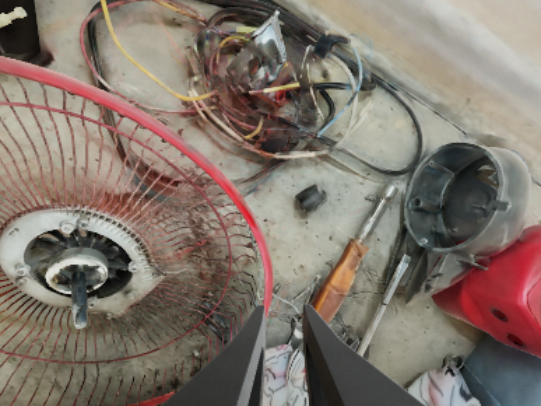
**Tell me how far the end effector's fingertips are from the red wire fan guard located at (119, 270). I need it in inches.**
About 7.1 inches

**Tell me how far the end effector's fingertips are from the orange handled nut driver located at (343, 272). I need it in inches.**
About 6.1 inches

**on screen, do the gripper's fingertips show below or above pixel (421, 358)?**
Above

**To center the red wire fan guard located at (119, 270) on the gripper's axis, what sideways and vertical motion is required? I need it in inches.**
5.4 inches to the left; 1.7 inches down

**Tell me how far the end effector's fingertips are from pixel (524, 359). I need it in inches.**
About 10.1 inches

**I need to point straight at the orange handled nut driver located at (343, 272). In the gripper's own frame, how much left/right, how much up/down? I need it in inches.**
2.3 inches to the right; 2.5 inches down

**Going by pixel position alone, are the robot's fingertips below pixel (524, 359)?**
No

